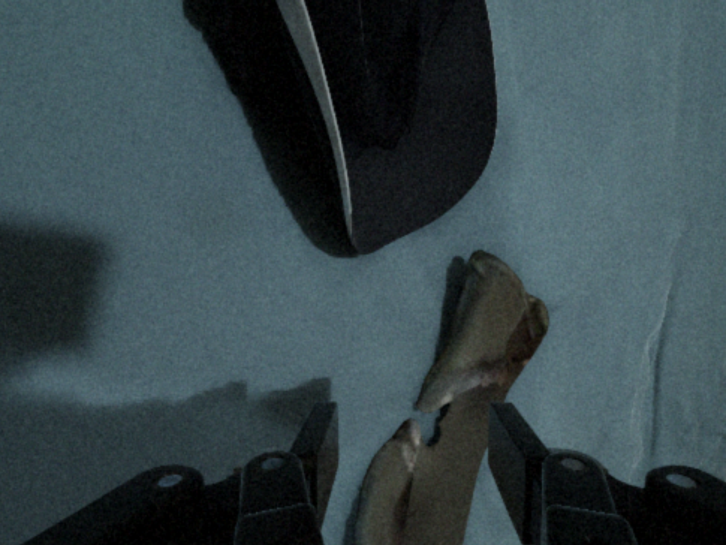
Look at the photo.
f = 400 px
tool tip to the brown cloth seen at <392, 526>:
0.137 metres.
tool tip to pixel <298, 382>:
0.089 metres.
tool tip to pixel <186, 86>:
0.166 metres.
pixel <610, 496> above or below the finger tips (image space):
Below.
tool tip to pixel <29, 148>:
0.161 metres.
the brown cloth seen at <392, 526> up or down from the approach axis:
Down.
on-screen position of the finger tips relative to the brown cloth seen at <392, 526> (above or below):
Above.
